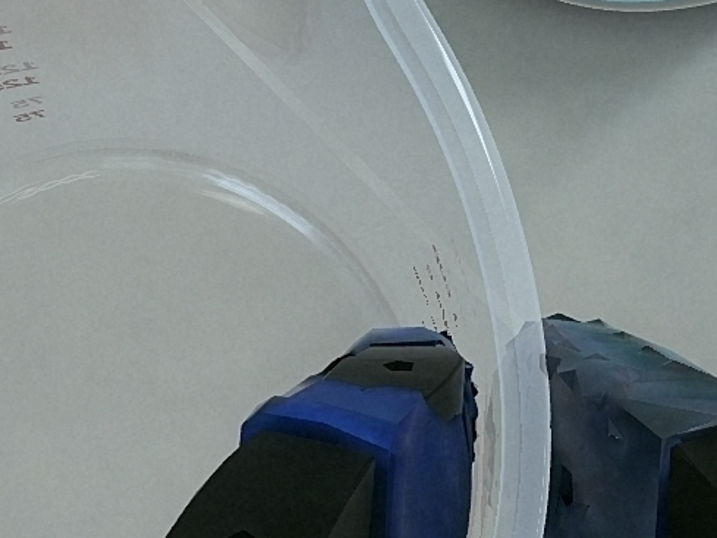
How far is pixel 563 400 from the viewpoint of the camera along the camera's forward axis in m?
0.100

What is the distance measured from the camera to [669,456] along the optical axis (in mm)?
91

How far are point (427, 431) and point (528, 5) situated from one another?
0.137 metres

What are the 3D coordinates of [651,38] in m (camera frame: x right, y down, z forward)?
(0.042, -0.032, 0.222)

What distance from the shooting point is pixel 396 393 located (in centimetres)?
9.5

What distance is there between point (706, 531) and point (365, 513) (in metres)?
0.020

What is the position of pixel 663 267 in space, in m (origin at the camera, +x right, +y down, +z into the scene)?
(0.043, 0.000, 0.217)

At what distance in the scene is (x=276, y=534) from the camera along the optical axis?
0.083m

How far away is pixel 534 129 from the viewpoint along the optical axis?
0.221m

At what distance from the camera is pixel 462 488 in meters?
0.105

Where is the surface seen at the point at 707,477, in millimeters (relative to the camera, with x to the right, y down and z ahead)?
(20, 12, 88)

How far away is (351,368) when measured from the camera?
0.100 meters

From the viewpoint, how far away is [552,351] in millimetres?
102

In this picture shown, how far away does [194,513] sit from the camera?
3.32 inches
